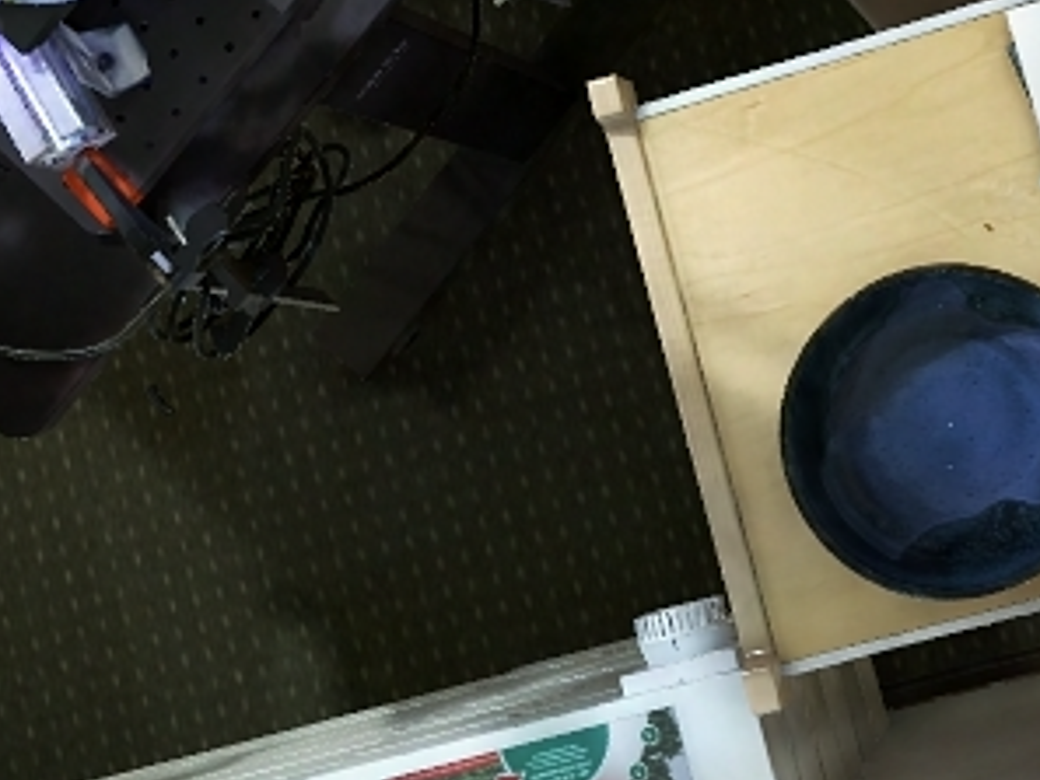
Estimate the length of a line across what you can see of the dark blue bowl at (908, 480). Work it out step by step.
Physical size ≈ 18.6 cm
Edges: (875, 583), (1027, 279)
Apparent size = √((1027 - 875)² + (583 - 279)²) = 340 px
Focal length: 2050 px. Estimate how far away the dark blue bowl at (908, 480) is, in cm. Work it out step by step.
Distance = focal length · physical size / apparent size = 2050 · 18.6 / 340 = 112.1 cm
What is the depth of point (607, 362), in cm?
193.9
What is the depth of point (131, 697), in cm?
199.8
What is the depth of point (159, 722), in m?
1.991
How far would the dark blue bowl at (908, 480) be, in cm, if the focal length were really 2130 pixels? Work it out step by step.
Distance = focal length · physical size / apparent size = 2130 · 18.6 / 340 = 116.5 cm
